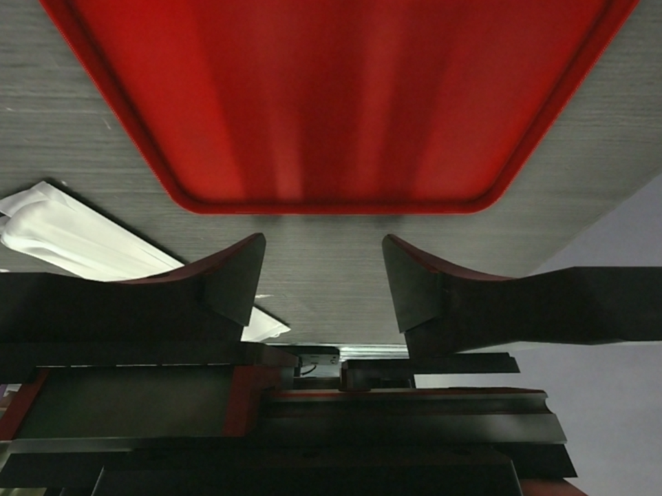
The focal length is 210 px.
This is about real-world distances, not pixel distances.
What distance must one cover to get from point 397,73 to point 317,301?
21.5cm

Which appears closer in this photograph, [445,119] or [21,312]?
[21,312]

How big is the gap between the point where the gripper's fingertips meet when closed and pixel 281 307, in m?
0.152

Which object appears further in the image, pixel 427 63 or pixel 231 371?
pixel 427 63

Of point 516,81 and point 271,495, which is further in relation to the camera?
point 516,81

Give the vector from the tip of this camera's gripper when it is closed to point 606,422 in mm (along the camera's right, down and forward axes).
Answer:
(249, 167, 42)

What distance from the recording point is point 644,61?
0.091 meters

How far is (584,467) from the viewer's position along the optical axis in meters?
0.200

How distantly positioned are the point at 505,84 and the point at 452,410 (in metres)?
0.133

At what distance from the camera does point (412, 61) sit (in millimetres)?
90

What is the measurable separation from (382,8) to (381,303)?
238mm

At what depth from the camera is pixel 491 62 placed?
90 millimetres

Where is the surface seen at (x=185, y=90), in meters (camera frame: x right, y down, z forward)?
(-0.067, -0.073, 0.097)

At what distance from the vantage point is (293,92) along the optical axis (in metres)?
0.098

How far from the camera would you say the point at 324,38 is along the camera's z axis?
84mm

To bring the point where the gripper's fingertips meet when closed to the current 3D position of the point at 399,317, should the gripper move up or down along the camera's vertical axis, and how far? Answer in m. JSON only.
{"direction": "down", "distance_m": 0.053}

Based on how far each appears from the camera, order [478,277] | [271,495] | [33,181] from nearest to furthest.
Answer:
1. [271,495]
2. [478,277]
3. [33,181]

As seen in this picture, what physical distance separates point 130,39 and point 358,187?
119 mm

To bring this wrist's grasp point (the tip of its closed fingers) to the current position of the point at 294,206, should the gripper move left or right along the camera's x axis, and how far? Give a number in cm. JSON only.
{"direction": "left", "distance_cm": 2.0}

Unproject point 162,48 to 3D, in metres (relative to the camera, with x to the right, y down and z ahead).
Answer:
(-0.069, -0.082, 0.086)

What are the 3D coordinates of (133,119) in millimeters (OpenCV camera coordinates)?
(-97, -63, 103)

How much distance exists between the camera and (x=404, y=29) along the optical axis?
0.083m

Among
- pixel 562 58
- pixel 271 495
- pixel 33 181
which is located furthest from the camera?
pixel 33 181

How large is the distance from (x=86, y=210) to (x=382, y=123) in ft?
0.647

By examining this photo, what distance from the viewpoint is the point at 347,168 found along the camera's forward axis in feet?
0.410

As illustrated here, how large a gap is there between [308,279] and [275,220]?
8.1 cm

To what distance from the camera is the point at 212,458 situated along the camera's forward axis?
2.7cm
